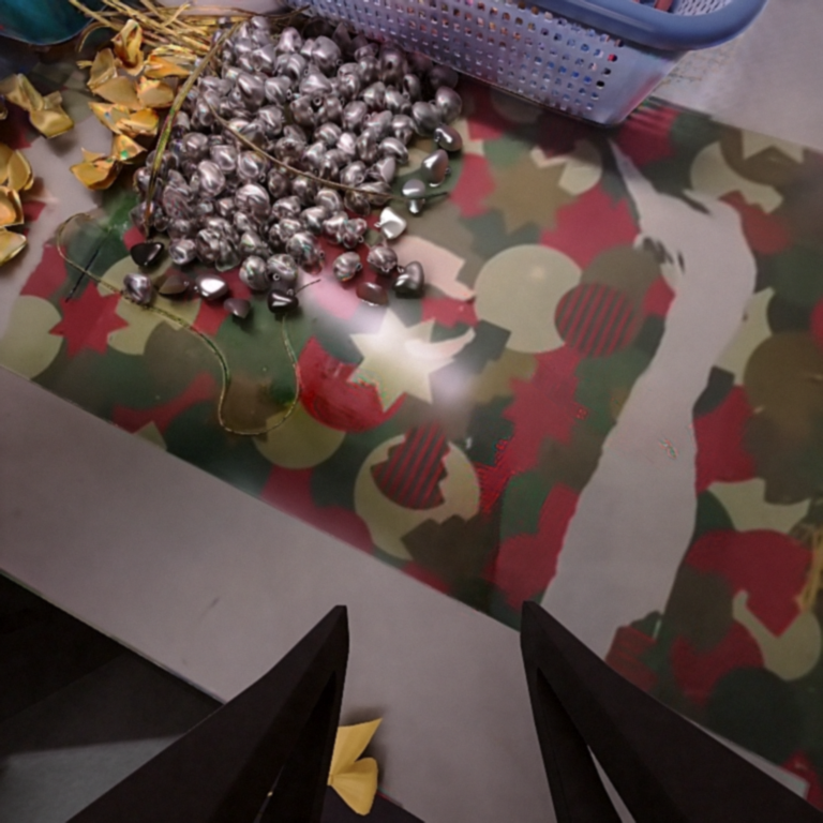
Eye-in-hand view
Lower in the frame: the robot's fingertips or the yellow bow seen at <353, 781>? The yellow bow seen at <353, 781>.
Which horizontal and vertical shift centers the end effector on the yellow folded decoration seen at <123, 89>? Left 172 millimeters and up 197 millimeters.
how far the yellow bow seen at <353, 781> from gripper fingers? 107 millimeters.
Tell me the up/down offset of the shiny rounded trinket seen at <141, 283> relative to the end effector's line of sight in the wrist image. Up 92 millimeters.
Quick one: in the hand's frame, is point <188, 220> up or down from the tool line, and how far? Up 124 millimeters.
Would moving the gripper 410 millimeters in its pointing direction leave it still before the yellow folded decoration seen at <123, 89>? No.
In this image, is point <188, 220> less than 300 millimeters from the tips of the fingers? Yes.
